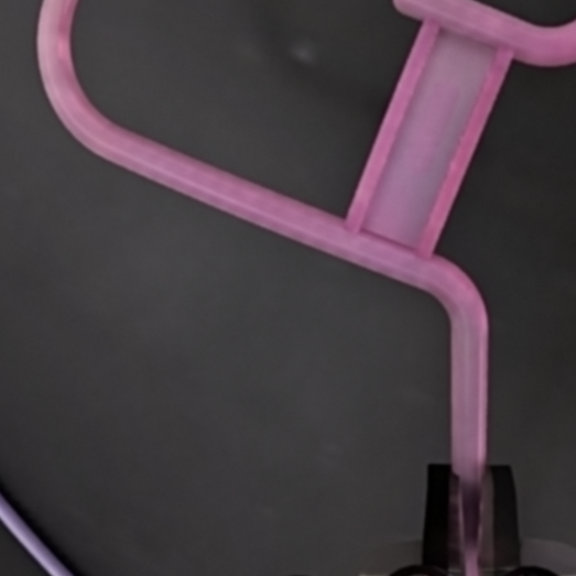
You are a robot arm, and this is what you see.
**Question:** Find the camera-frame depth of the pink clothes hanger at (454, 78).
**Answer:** Roughly 12.0 cm

